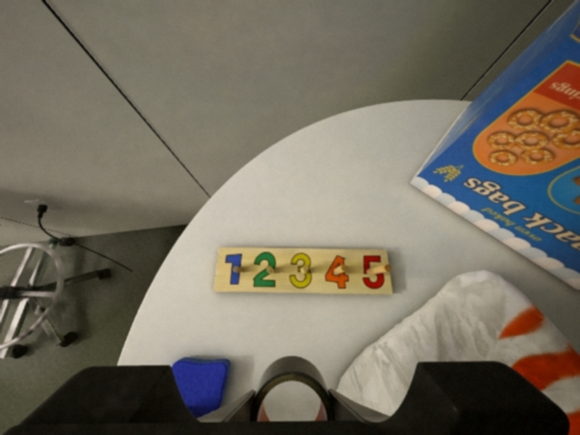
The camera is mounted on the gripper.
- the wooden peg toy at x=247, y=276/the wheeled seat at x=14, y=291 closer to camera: the wooden peg toy
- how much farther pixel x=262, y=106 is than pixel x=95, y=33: 203 mm
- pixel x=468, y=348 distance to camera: 204 mm
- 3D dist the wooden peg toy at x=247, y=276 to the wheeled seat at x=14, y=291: 1580 mm
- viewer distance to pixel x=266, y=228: 293 mm
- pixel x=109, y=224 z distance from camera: 1250 mm
